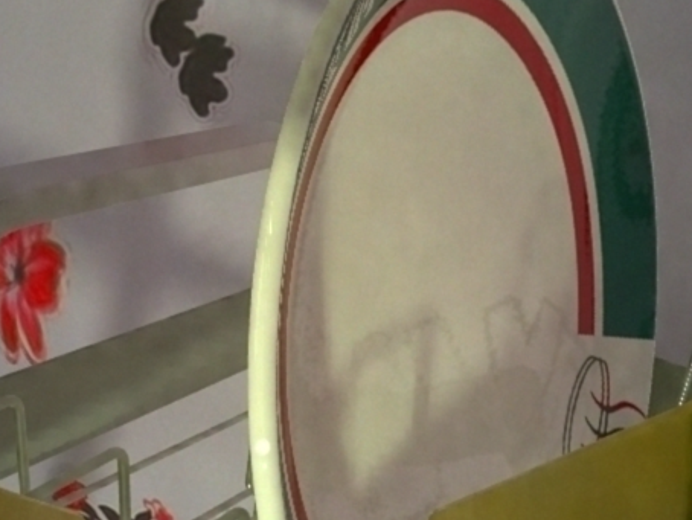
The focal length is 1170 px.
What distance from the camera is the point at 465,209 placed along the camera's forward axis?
284mm

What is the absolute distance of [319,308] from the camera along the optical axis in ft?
0.758

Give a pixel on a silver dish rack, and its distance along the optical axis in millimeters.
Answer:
(84, 403), 322 millimeters

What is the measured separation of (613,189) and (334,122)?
13.7cm

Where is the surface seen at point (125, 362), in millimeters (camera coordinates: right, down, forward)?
(-63, 29, 333)

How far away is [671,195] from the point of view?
0.485m

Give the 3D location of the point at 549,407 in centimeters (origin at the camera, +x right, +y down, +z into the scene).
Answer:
(5.7, 4.2, 33.1)

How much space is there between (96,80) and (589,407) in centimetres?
40.0

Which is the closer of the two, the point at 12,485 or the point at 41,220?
the point at 41,220

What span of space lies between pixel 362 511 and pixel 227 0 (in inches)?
15.53

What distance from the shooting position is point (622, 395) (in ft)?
1.136

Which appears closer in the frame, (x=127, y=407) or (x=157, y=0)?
(x=127, y=407)

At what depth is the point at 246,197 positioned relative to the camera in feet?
1.990

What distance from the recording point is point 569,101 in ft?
1.052

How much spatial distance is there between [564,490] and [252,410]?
0.452 ft

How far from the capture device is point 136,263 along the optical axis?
0.657 metres

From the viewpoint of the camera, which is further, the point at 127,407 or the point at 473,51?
the point at 127,407

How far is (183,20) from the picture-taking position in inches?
23.98
